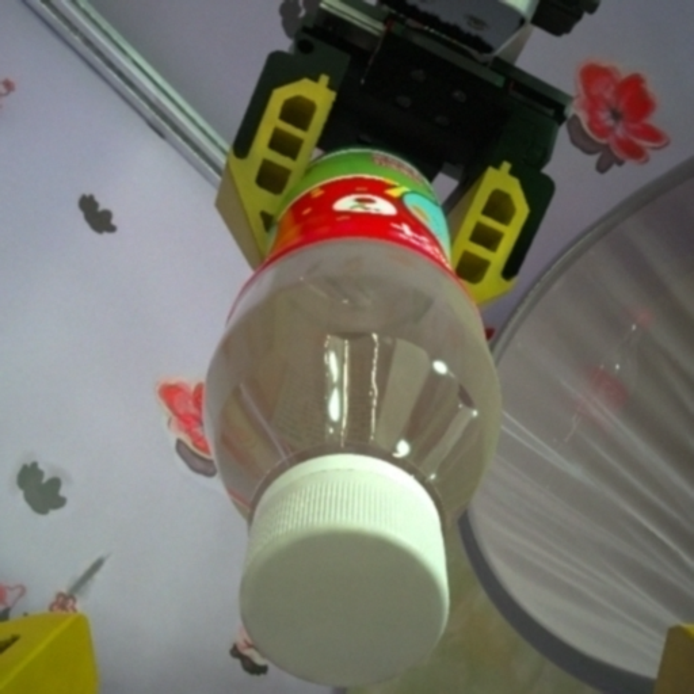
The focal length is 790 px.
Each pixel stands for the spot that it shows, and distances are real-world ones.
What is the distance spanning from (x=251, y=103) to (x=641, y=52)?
583mm

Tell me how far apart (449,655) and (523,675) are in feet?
0.26

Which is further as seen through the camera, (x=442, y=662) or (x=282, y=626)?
(x=442, y=662)

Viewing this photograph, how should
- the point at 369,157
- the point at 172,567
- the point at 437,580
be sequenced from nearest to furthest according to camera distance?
the point at 437,580 → the point at 369,157 → the point at 172,567

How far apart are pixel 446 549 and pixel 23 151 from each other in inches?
20.76

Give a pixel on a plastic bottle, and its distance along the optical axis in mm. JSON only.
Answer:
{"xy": [292, 391], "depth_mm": 134}

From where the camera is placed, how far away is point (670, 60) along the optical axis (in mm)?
720

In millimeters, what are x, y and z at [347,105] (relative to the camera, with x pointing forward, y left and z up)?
(303, 0, 93)

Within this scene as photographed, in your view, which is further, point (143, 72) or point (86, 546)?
point (143, 72)

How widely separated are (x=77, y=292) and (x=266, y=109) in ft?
1.57

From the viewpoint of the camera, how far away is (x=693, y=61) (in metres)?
0.72

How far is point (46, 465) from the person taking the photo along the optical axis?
0.61 m

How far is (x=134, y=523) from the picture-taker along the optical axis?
0.64 meters

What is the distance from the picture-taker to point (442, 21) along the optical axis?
0.24 meters

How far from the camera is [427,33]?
0.922 ft

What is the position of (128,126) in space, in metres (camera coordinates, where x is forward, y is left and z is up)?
(0.811, 0.225, 0.226)

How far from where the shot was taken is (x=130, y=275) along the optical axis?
0.74m

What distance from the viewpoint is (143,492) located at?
660 millimetres
